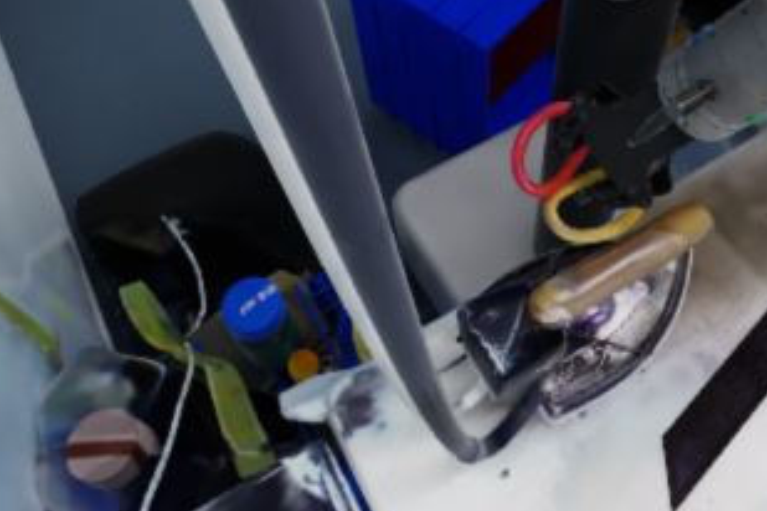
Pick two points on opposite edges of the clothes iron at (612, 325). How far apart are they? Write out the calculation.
Actual size ≈ 14.2 cm
Endpoints: (564, 245), (640, 371)
Apparent size = √((640 − 564)² + (371 − 245)²) = 147 px
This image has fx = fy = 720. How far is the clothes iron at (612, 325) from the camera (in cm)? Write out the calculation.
Distance = focal length × actual size ÷ apparent size = 720 × 14.2 ÷ 147 = 69.6 cm
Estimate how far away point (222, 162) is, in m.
1.666
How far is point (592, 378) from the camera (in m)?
0.647
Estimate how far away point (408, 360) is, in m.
0.287
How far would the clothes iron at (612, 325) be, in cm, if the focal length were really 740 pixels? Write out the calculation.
Distance = focal length × actual size ÷ apparent size = 740 × 14.2 ÷ 147 = 71.5 cm
